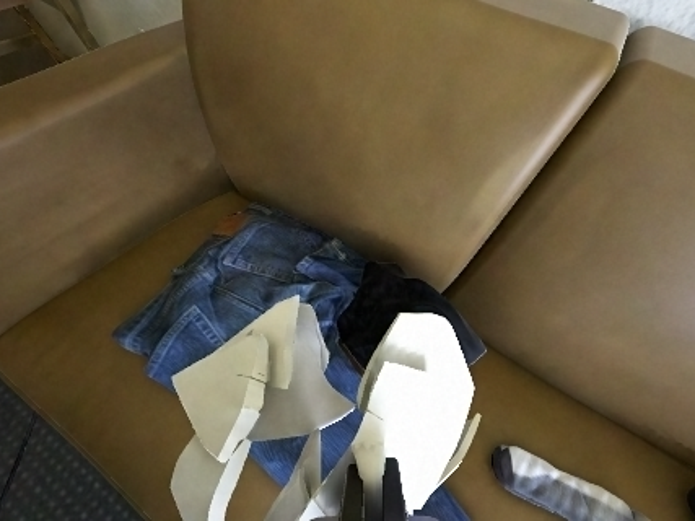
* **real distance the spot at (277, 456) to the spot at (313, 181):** 0.418 metres
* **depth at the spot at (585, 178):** 0.289 metres
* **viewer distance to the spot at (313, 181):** 0.492 metres
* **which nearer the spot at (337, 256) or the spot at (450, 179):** the spot at (450, 179)
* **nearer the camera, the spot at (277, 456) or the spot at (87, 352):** the spot at (277, 456)
